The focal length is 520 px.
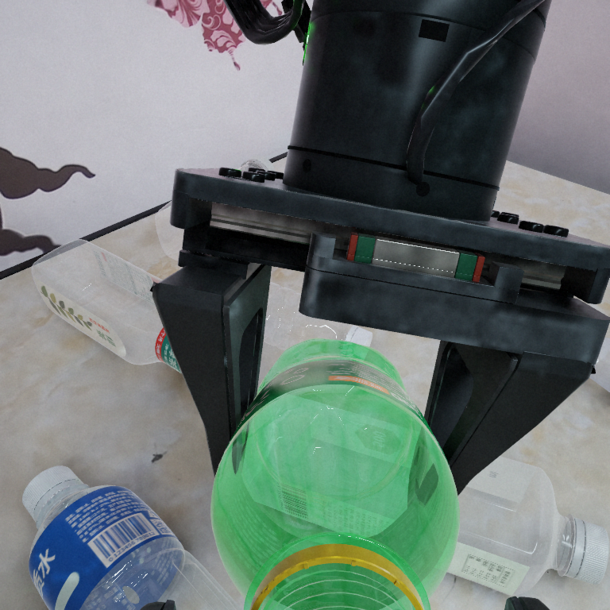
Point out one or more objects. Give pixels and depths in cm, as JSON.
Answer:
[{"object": "green plastic bottle", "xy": [358, 515], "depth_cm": 9.4}]

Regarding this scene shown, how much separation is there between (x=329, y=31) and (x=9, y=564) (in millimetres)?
336

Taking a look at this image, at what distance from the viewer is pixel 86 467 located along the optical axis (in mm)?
351

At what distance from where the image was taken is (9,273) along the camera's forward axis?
546 mm

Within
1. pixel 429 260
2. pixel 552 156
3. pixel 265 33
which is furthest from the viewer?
pixel 552 156

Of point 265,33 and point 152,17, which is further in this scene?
point 152,17

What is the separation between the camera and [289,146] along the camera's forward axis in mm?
136

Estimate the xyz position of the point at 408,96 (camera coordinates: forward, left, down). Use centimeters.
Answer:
(11.2, -2.3, -4.5)

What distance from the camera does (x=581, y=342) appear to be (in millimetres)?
117

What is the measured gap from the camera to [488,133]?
0.390ft

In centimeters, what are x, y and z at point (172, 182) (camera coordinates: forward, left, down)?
(66.7, 17.0, -15.8)

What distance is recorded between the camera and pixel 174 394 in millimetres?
397

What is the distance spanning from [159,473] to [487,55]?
1.043 ft

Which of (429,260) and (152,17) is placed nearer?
(429,260)

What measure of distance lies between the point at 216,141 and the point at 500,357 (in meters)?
0.631

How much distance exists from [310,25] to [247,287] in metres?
0.069

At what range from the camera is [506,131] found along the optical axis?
123mm

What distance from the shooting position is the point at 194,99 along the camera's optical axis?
64.1cm
